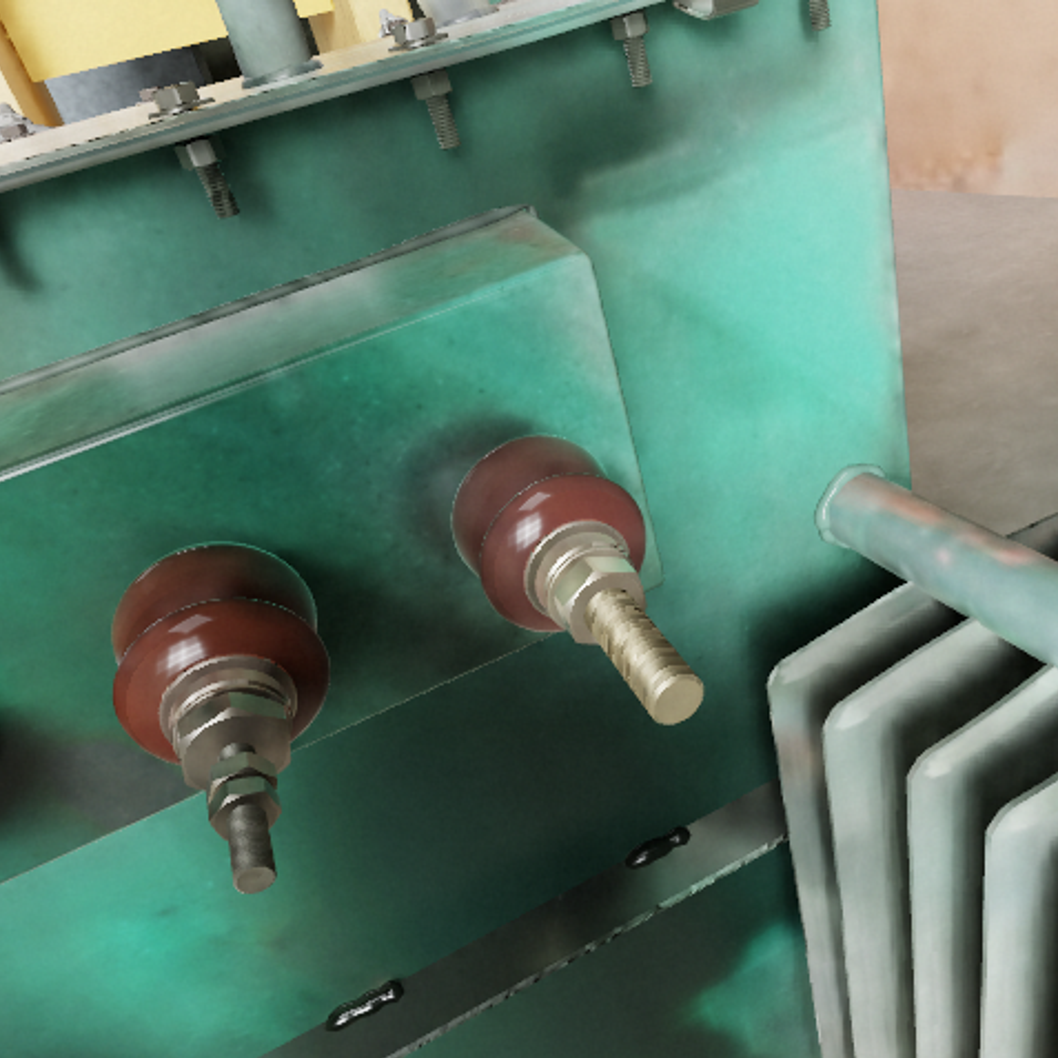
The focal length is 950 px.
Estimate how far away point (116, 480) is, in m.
0.340
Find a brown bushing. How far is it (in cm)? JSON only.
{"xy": [214, 708], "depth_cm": 30.6}
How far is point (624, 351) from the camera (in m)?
0.489
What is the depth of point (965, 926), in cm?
52.3
